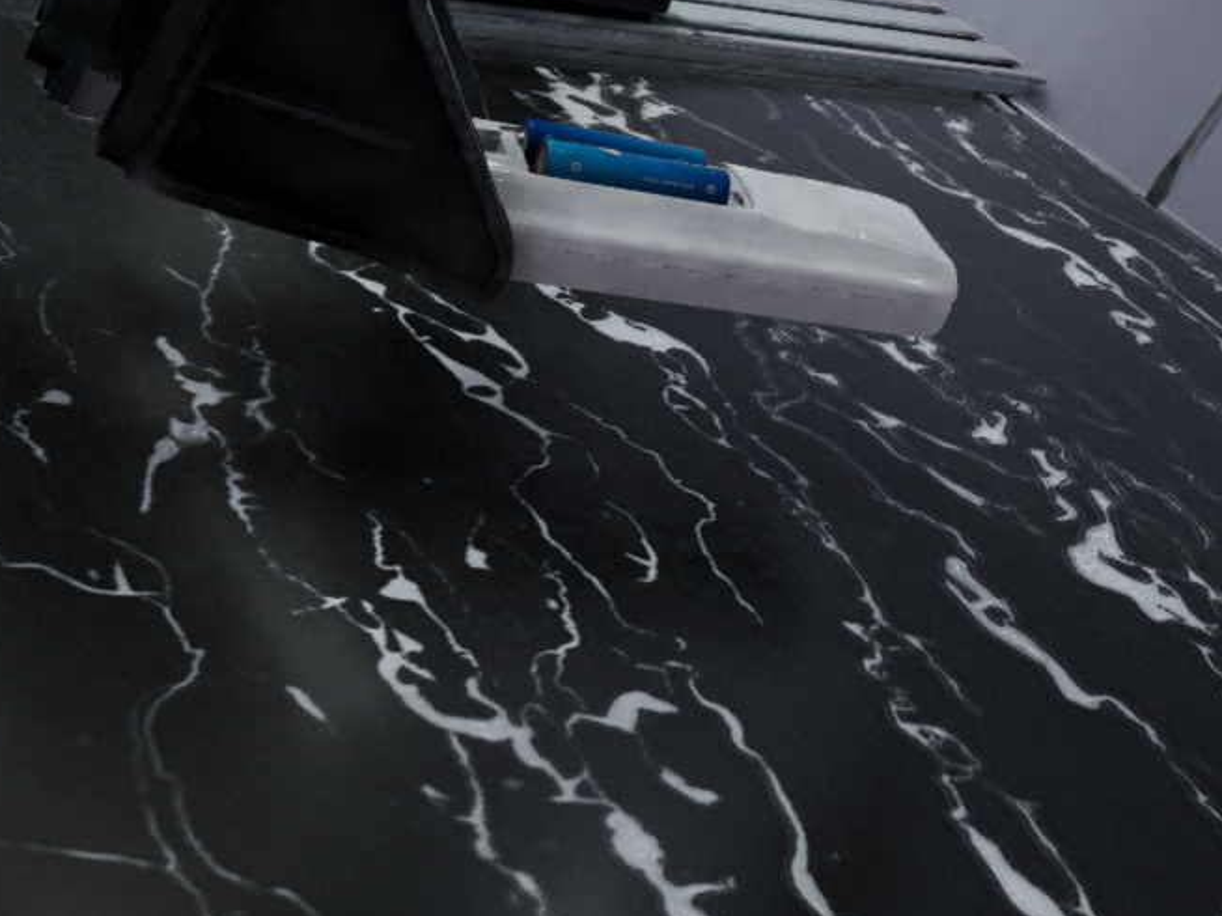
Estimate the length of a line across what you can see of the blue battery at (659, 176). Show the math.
True size: about 4.4 cm
Opposite edges: (535, 155), (730, 188)
Apparent size = sqrt((730 - 535)^2 + (188 - 155)^2) = 198 px
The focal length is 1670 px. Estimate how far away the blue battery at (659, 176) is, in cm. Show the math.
Depth = focal length * true size / apparent size = 1670 * 4.4 / 198 = 37.1 cm
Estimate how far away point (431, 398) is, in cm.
38.3
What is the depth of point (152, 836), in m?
0.252
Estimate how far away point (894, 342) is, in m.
0.492
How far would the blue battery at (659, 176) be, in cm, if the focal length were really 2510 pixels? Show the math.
Depth = focal length * true size / apparent size = 2510 * 4.4 / 198 = 55.8 cm
